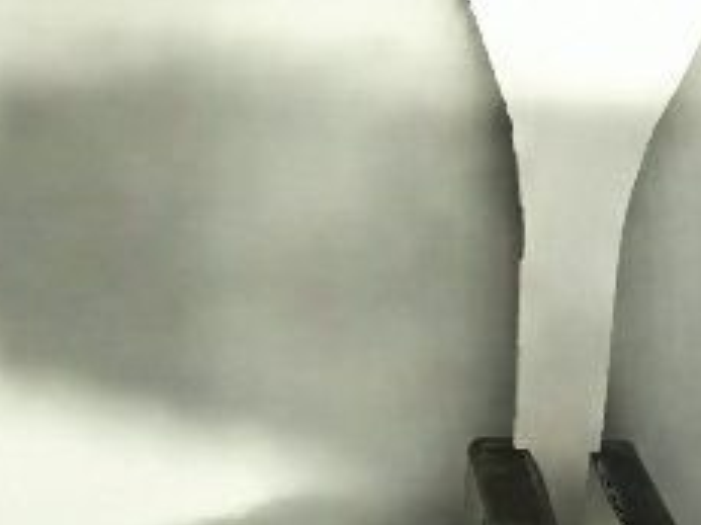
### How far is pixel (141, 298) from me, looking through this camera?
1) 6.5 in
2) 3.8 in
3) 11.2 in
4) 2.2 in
1) 6.5 in

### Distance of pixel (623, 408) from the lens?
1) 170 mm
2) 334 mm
1) 170 mm

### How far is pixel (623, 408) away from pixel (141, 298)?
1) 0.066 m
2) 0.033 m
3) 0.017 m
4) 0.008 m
1) 0.066 m

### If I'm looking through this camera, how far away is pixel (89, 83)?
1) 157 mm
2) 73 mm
1) 157 mm

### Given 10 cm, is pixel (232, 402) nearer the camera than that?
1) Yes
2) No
2) No

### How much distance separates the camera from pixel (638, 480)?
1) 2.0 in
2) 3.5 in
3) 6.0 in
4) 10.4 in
3) 6.0 in

